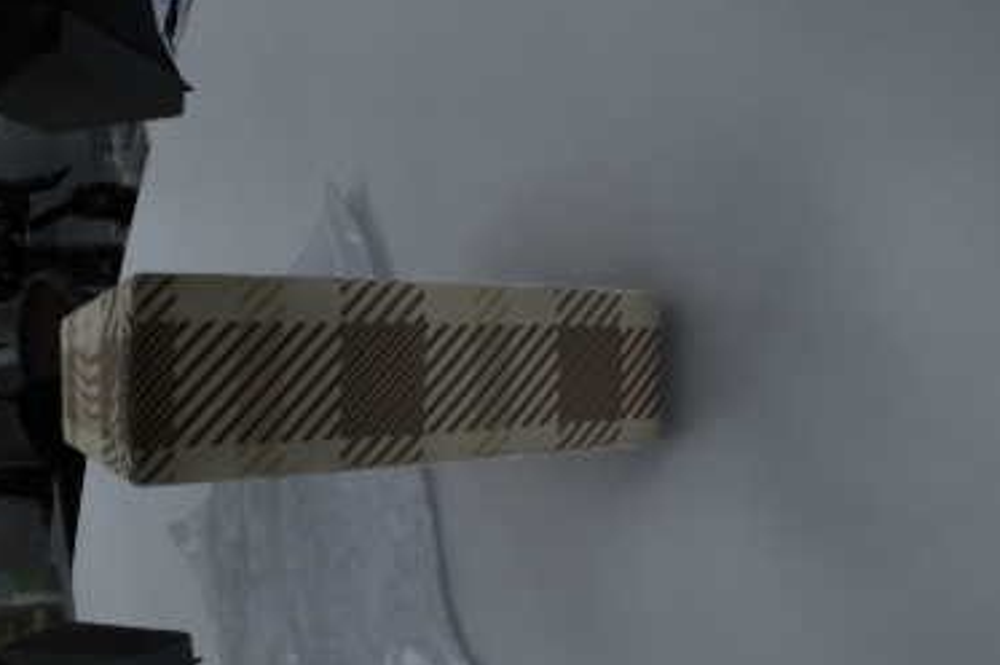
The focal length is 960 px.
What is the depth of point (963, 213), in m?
0.14
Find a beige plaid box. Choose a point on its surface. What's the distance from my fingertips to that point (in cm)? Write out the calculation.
Where the fingertips would meet: pixel (147, 376), depth ≈ 15.7 cm
Beige plaid box: pixel (256, 406), depth ≈ 14.0 cm
Forward = object depth - fingertip depth = 14.0 - 15.7 = -1.7 cm
Right of the fingertips ≈ 2.7 cm
Down from the fingertips ≈ 0.5 cm
Total distance = √(forward² + right² + down²) = √((-1.7)² + 2.7² + 0.5²) = 3.2 cm
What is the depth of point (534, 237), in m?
0.23
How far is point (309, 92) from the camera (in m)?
0.35
